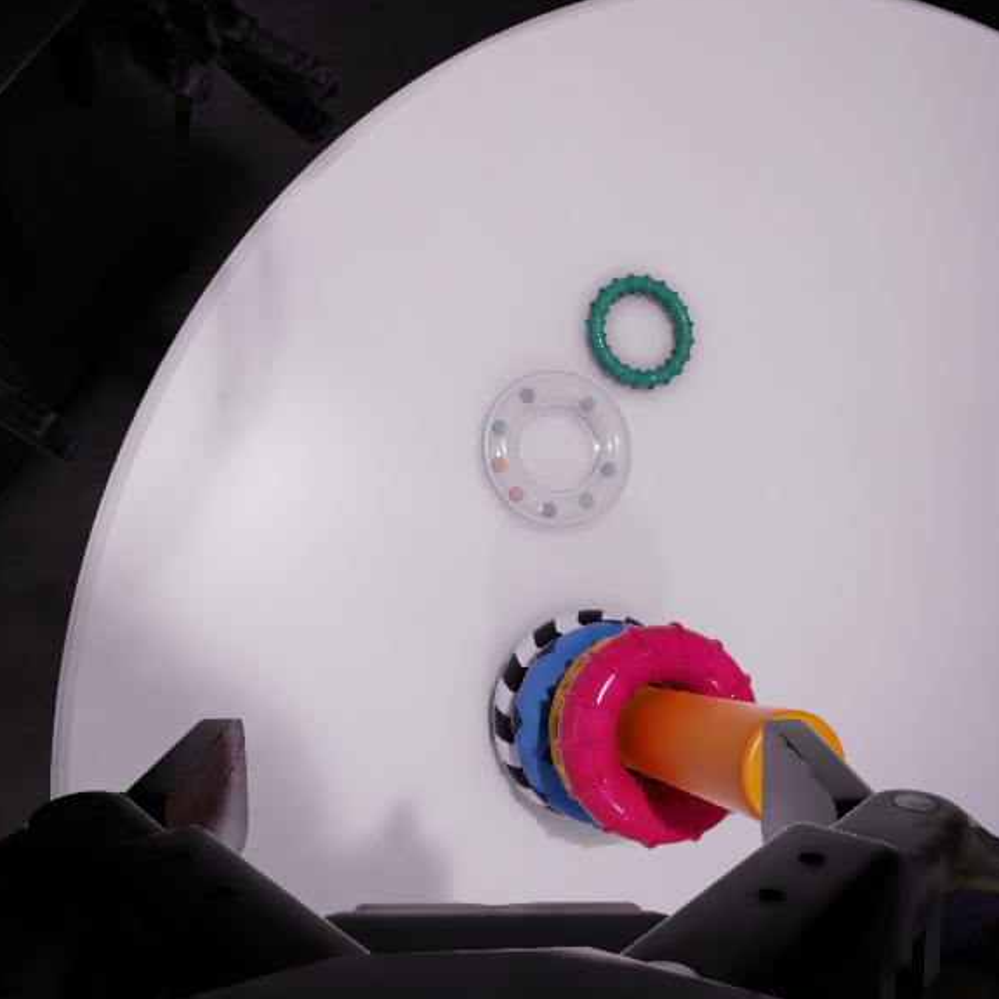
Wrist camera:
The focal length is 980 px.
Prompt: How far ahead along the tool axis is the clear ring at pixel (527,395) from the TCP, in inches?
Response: Close to 12.7in.

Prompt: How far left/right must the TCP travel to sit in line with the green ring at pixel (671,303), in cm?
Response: It's 9.0cm to the right.

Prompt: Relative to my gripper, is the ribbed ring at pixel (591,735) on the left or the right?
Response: It's right for the ribbed ring at pixel (591,735).

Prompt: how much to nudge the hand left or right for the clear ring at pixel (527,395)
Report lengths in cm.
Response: That's 1.0cm to the right.

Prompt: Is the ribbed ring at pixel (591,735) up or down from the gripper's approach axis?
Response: The gripper should go down.

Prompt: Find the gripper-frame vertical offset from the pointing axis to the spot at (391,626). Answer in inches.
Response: Move 1.8in down.

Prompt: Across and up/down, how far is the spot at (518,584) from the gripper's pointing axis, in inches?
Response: It's 0.2in to the right and 1.1in down.

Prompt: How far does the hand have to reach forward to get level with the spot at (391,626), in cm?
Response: Around 30.4cm to go.

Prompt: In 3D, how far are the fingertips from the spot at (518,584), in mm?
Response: About 329mm straight-line.

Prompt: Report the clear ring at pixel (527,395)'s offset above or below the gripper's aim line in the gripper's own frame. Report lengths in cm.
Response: Go 6.9cm up.

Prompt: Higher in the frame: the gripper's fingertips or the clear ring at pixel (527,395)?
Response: In the frame, the clear ring at pixel (527,395) appears higher than the gripper's fingertips.

